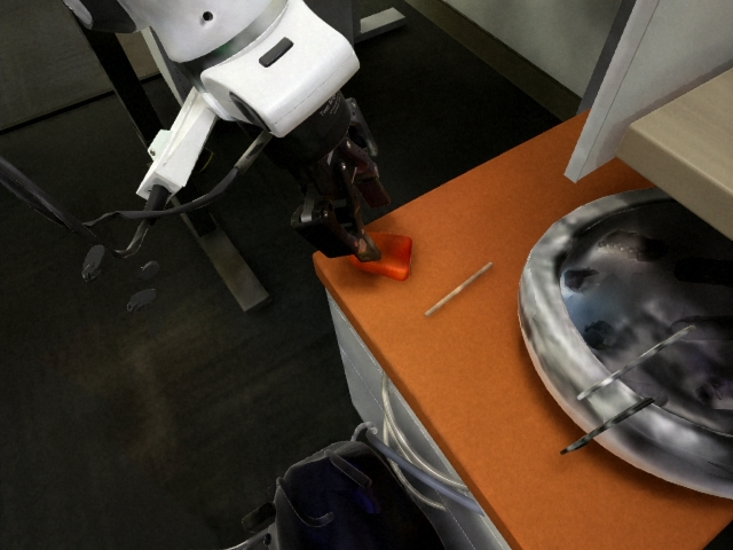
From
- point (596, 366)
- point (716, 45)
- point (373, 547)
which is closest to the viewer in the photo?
point (596, 366)

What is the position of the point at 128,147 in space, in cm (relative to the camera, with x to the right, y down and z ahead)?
(-73.4, -39.4, 140.3)

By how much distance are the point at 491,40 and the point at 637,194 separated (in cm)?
133.5

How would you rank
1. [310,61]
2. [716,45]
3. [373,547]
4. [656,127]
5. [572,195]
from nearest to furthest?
[310,61], [656,127], [716,45], [373,547], [572,195]

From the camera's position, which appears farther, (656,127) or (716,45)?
(716,45)

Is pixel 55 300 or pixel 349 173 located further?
pixel 55 300

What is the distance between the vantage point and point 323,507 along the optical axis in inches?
18.94

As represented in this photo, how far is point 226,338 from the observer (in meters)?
1.033

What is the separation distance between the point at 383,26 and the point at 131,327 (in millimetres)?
1326

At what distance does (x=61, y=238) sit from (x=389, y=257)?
1.140 meters

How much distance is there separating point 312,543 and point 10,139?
5.280 ft

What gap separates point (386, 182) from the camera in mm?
1272

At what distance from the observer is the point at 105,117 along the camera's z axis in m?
1.487

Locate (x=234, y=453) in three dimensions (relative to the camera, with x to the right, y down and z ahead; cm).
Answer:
(-26.1, 35.1, 89.6)

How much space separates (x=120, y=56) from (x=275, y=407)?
70.0 centimetres

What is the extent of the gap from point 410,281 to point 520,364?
129mm

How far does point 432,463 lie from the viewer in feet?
1.614

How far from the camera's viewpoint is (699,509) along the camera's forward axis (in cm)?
33.5

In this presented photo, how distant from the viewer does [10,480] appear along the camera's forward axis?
34.92 inches

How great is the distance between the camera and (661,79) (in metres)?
0.321

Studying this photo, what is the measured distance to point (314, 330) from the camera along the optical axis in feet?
3.391

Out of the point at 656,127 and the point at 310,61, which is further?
the point at 656,127

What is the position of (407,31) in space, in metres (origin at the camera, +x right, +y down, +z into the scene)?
(0.151, -0.901, 1.682)
